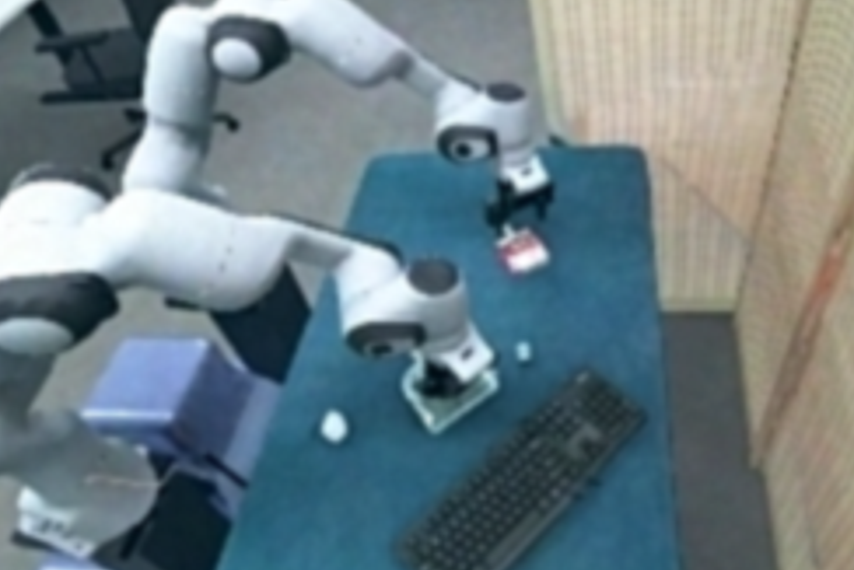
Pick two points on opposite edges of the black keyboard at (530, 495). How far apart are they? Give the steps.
Physical span: about 15.9 cm
Edge pixels: (487, 451), (557, 523)
Apparent span = sqrt((557 - 487)^2 + (523 - 451)^2) = 100 px
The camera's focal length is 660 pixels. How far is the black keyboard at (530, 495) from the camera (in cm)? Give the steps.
Distance from the camera = focal length * physical span / apparent span = 660 * 15.9 / 100 = 104.9 cm
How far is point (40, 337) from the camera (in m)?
0.636
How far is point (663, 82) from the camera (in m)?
1.560
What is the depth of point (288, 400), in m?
1.235
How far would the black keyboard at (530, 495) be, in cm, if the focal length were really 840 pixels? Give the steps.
Distance from the camera = focal length * physical span / apparent span = 840 * 15.9 / 100 = 133.6 cm
